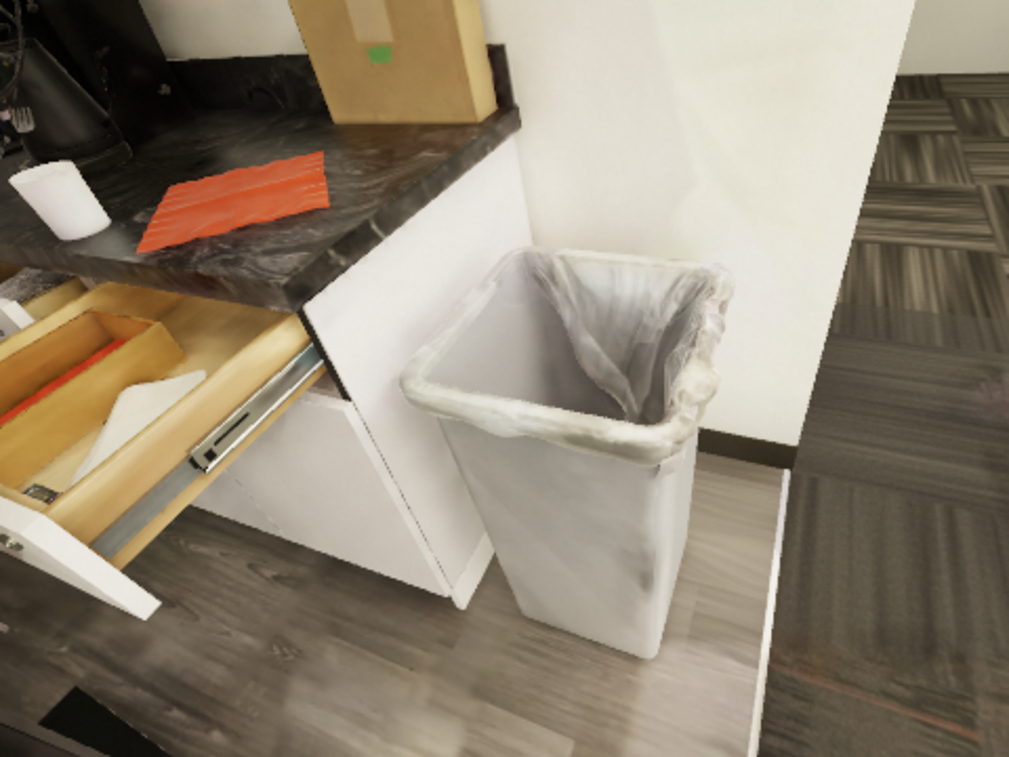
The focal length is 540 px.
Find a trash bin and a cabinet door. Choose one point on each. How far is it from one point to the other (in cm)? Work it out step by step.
Trash bin: at (625, 343), depth ≈ 89.6 cm
Cabinet door: at (303, 453), depth ≈ 88.7 cm
Gap in the image plane ≈ 56.2 cm
Depth gap = 89.6 - 88.7 = 0.9 cm
Straight-line distance = sqrt(gap in the image plane^2 + depth gap^2) = sqrt(56.2^2 + 0.9^2) = 56.2 cm
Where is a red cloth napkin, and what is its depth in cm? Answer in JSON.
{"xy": [179, 226], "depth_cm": 73.5}
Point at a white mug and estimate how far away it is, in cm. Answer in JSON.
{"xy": [62, 194], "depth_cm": 71.0}
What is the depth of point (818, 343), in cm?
109.5
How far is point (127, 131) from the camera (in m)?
1.069
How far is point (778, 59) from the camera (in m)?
0.804
